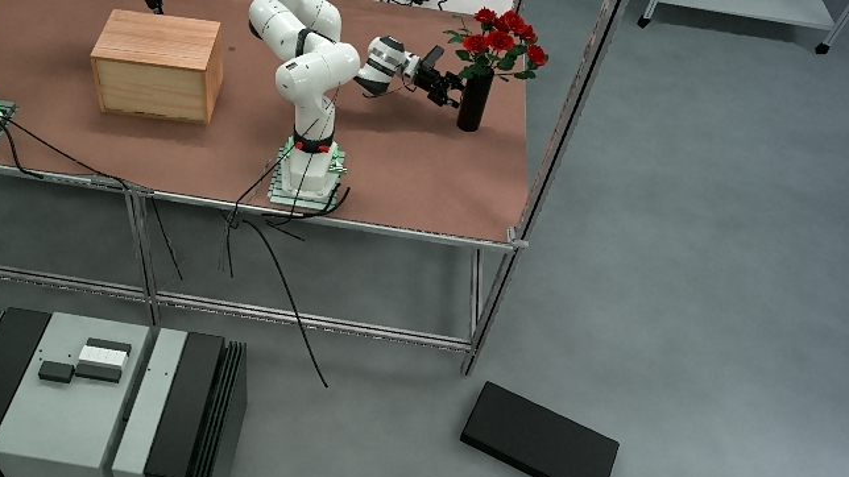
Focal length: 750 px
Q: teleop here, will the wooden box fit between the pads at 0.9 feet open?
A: No.
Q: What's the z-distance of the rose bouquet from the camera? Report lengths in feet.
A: About 7.2 feet from the camera.
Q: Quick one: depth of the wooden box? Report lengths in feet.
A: Maybe 7.4 feet.
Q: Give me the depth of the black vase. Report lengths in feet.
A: It's about 8.0 feet away.
